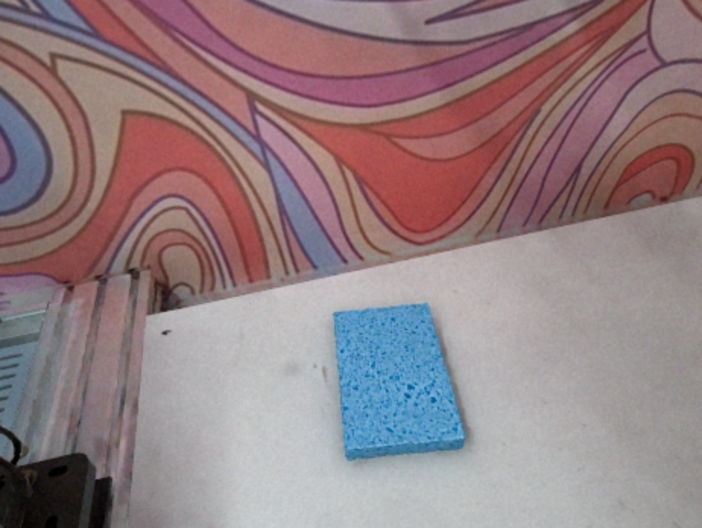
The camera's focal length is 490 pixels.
Operator: How wide is the blue cleaning sponge from the gripper's point of view?
Robot: 74 millimeters
Operator: Camera-to-blue cleaning sponge range?
Robot: 340 millimeters
